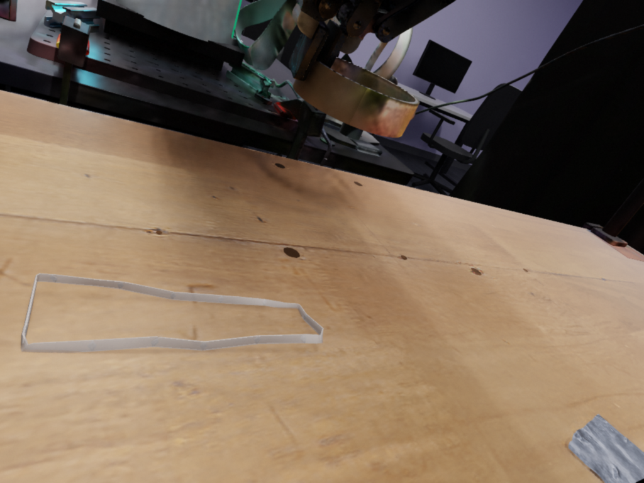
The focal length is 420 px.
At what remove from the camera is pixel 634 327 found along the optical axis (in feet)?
1.149

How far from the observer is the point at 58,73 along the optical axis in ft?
1.216

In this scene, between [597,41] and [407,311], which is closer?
[407,311]

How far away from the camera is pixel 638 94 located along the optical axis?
0.707 metres

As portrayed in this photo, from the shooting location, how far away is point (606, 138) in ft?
2.433

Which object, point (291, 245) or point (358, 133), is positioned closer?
point (291, 245)

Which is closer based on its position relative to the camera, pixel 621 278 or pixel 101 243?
pixel 101 243

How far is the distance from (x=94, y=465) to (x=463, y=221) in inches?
14.96

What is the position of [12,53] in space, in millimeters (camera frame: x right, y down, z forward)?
(-272, -165, 368)

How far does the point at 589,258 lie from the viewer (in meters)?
0.501

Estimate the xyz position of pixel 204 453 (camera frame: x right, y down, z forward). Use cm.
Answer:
(-3.3, 5.9, 11.6)

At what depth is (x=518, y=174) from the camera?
851mm

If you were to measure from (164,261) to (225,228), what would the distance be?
49 millimetres

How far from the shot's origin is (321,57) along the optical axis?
0.264m

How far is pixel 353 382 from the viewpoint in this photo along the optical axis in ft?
0.537

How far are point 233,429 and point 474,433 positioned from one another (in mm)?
98

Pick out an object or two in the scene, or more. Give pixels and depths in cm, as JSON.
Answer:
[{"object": "tape roll", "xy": [378, 107], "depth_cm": 26.0}]

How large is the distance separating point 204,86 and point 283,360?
0.415 meters
